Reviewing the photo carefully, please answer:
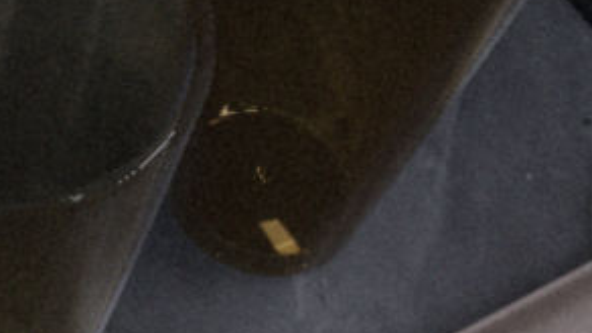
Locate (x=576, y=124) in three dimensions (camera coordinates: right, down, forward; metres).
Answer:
(0.095, -0.014, 0.428)

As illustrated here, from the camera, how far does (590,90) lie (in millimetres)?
440

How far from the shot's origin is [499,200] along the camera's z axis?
39.9cm

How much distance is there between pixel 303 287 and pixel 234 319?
0.024 metres

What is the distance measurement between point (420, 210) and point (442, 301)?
0.032m

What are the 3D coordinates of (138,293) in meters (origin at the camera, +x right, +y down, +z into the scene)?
(-0.044, 0.035, 0.347)

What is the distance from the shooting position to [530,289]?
1.252ft

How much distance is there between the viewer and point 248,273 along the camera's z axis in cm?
36.0

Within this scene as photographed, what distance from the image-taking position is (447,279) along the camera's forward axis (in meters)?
0.376

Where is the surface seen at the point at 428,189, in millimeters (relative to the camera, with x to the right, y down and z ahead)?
(42, 7, 394)

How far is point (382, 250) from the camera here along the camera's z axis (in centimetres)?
37.6

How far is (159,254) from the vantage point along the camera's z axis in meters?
0.356

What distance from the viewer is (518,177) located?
1.335 ft

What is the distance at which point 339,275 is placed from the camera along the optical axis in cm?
36.7
